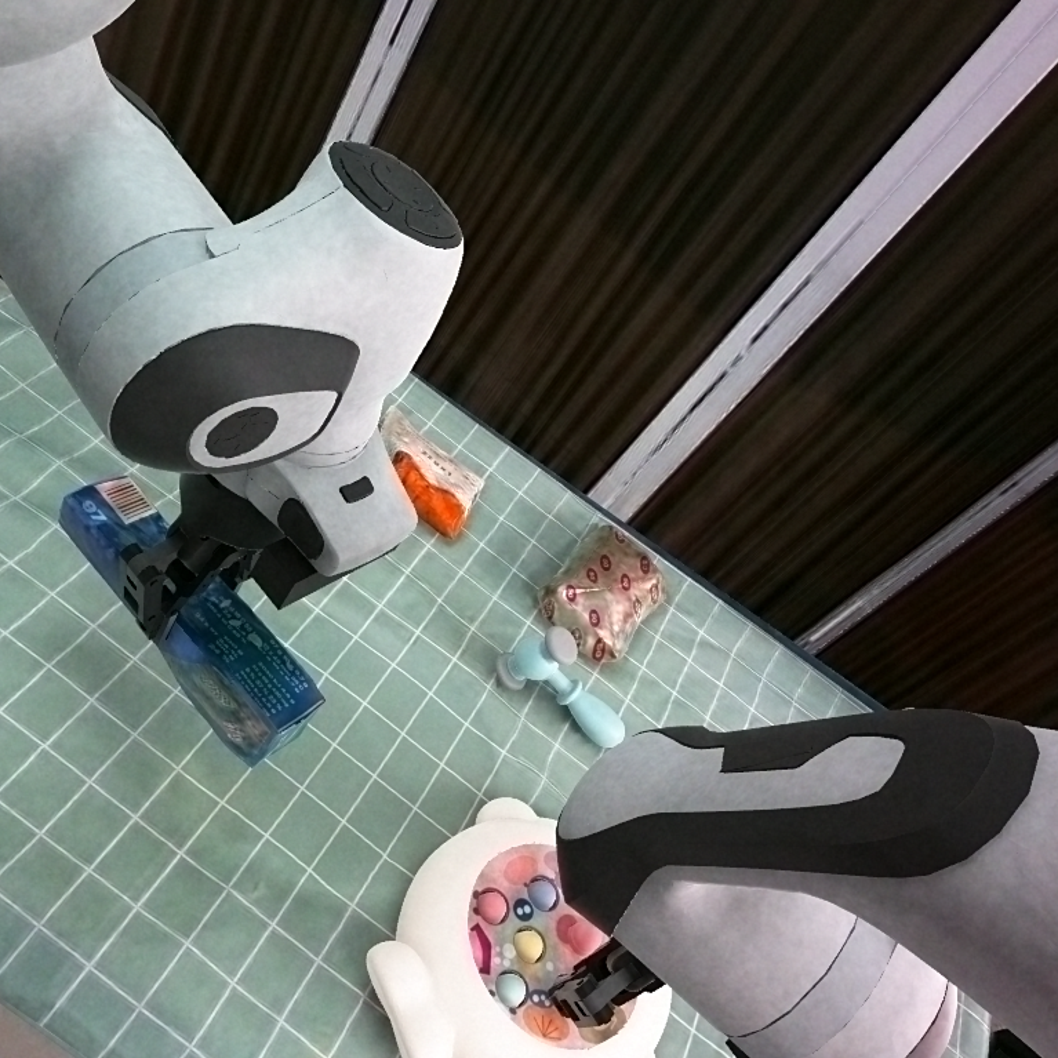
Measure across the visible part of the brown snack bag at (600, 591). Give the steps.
Actual size ≈ 9.1 cm
Edge pixels: (567, 561), (638, 625)
Apparent size = √((638 - 567)² + (625 - 561)²) = 96 px
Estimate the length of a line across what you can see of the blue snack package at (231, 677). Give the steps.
Actual size ≈ 6.8 cm
Edge pixels: (194, 707), (279, 640)
Apparent size = √((279 - 194)² + (707 - 640)²) = 108 px
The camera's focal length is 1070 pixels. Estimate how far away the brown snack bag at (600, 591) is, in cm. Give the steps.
Depth = focal length × actual size / apparent size = 1070 × 9.1 / 96 = 101.4 cm
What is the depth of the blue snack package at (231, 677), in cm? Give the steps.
Depth = focal length × actual size / apparent size = 1070 × 6.8 / 108 = 67.4 cm
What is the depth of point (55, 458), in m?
0.858
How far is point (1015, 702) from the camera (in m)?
1.259
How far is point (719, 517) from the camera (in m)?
1.311
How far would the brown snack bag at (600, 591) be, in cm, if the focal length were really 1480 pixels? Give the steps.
Depth = focal length × actual size / apparent size = 1480 × 9.1 / 96 = 140.3 cm
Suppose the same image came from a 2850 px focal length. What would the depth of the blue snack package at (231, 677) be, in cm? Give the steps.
Depth = focal length × actual size / apparent size = 2850 × 6.8 / 108 = 179.4 cm
